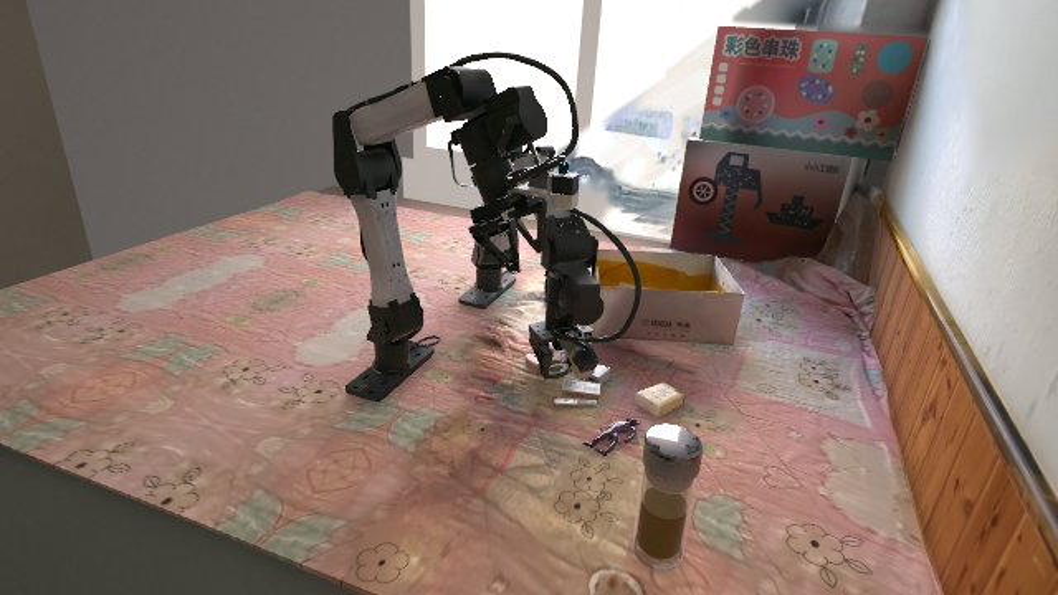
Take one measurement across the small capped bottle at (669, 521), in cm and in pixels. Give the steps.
Real size: about 6.4 cm
Opposite edges: (635, 515), (689, 525)
Apparent size = sqrt((689 - 635)^2 + (525 - 515)^2) = 55 px
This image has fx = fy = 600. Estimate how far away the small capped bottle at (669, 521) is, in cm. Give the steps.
Distance = focal length * real size / apparent size = 600 * 6.4 / 55 = 69.8 cm
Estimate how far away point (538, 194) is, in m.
0.81
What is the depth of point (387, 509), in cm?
81.5
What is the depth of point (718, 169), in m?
1.75
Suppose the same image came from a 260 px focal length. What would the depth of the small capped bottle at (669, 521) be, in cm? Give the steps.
Distance = focal length * real size / apparent size = 260 * 6.4 / 55 = 30.3 cm
